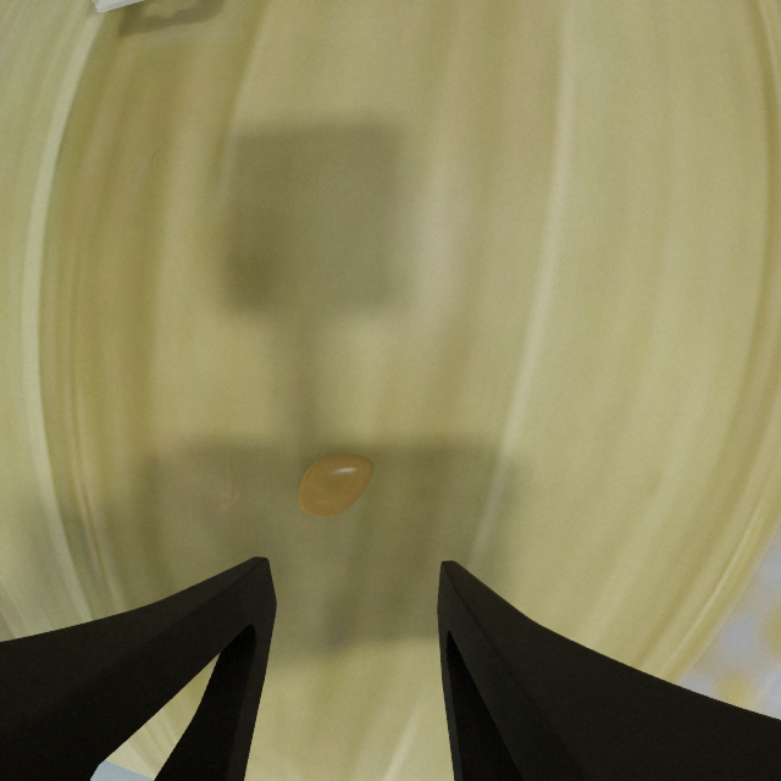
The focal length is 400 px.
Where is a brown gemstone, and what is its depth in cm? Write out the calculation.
Location: (339, 489)
Edge pixels: (306, 470), (359, 497)
Size in pixels = √((359 - 306)² + (497 - 470)²) = 59 px
Actual size ≈ 1.4 cm
Depth = focal length · actual size / size in pixels = 400 · 1.4 / 59 = 9.5 cm
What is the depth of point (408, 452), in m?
0.098
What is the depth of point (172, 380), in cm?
9.1
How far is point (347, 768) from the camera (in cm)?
14.5
